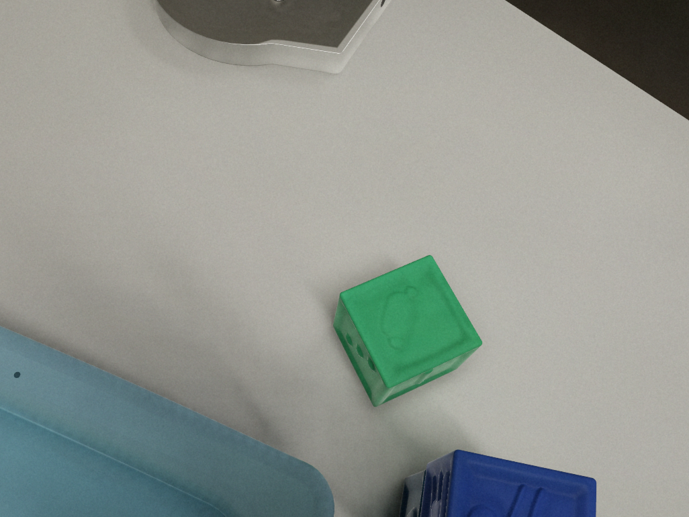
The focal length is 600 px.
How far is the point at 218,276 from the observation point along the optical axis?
35.9 cm

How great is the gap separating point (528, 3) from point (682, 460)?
50.62 inches

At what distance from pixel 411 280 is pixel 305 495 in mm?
128

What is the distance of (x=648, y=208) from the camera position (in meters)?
0.405

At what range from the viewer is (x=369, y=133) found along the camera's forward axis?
1.351 feet

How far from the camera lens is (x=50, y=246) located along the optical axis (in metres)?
0.358

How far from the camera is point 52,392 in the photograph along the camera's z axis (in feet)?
0.750

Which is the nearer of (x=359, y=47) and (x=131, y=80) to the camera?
(x=131, y=80)

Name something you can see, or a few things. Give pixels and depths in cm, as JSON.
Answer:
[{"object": "green block", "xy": [381, 325], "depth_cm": 30.1}]

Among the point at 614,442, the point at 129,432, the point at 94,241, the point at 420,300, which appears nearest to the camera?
the point at 129,432

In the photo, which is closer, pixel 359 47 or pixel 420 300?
pixel 420 300

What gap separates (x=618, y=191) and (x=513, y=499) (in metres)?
0.258

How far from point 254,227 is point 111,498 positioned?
0.174 metres

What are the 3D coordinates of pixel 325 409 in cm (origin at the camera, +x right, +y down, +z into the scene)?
(-1.1, 8.3, 33.3)

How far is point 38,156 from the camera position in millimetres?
382

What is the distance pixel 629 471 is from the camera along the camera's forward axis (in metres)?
0.334

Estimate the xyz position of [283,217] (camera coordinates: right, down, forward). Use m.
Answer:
(-0.038, -0.026, 0.380)

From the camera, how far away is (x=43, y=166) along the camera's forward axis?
14.95 inches
